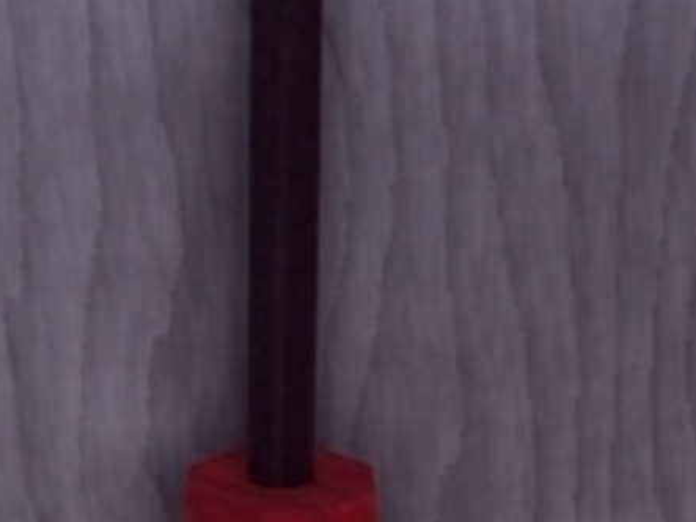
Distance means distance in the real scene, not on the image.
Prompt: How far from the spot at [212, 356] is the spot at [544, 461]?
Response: 1.1 inches

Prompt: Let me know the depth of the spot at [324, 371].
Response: 5.0 inches

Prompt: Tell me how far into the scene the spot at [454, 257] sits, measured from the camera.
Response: 4.9 inches

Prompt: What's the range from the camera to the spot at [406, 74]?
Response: 4.7 inches

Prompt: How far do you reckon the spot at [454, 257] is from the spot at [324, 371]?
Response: 0.5 inches

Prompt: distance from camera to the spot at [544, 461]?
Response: 5.1 inches

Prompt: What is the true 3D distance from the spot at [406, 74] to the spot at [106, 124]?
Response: 0.9 inches

